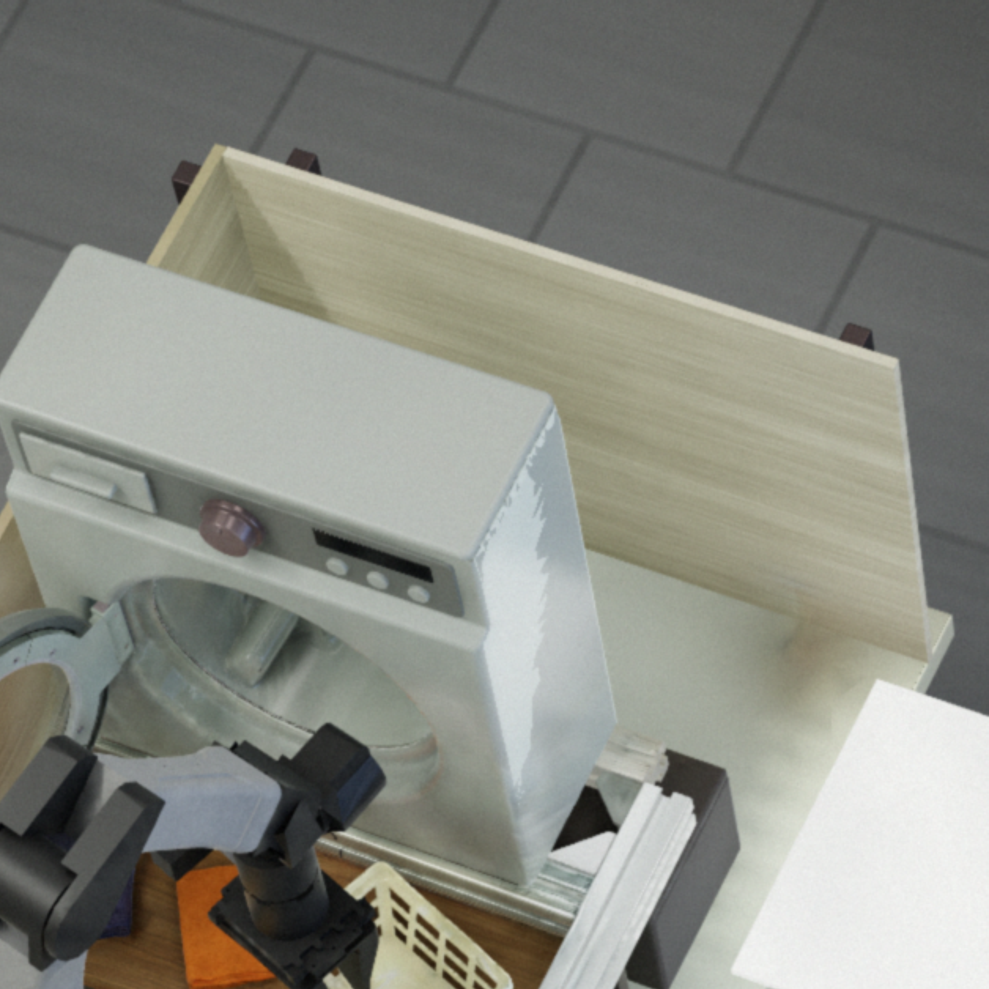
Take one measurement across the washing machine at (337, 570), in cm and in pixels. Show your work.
Real span ≈ 47.3 cm
Edges: (9, 454), (606, 665)
Span in pixels = √((606 − 9)² + (665 − 454)²) = 633 px
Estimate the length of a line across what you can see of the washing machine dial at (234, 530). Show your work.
Real span ≈ 4.8 cm
Edges: (200, 513), (261, 544)
Span in pixels = √((261 − 200)² + (544 − 513)²) = 68 px
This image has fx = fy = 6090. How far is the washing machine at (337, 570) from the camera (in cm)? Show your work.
Depth = focal length × real span / span in pixels = 6090 × 47.3 / 633 = 455.1 cm
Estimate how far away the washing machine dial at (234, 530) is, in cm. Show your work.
Depth = focal length × real span / span in pixels = 6090 × 4.8 / 68 = 429.9 cm
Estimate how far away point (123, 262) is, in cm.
430.5
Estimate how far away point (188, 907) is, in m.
4.578
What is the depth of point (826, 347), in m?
4.407
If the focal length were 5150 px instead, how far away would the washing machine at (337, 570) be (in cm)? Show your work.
Depth = focal length × real span / span in pixels = 5150 × 47.3 / 633 = 384.8 cm
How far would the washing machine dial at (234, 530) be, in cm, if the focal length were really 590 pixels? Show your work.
Depth = focal length × real span / span in pixels = 590 × 4.8 / 68 = 41.6 cm
